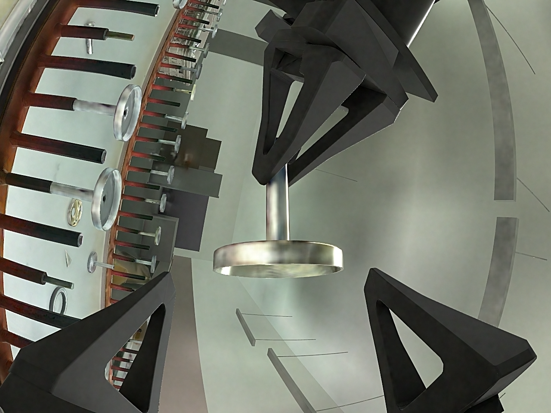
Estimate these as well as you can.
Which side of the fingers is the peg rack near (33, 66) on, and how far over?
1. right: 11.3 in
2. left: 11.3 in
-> 2
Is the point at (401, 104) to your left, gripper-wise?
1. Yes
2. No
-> 2
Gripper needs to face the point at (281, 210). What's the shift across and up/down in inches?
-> right: 0.3 in, up: 0.7 in
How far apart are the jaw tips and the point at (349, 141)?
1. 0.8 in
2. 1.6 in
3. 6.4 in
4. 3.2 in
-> 4
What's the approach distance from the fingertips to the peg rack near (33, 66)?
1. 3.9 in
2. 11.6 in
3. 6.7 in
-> 3
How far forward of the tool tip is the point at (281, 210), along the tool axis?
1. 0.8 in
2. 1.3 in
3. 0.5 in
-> 2
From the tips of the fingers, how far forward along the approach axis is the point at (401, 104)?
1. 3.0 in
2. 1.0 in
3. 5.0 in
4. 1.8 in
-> 4
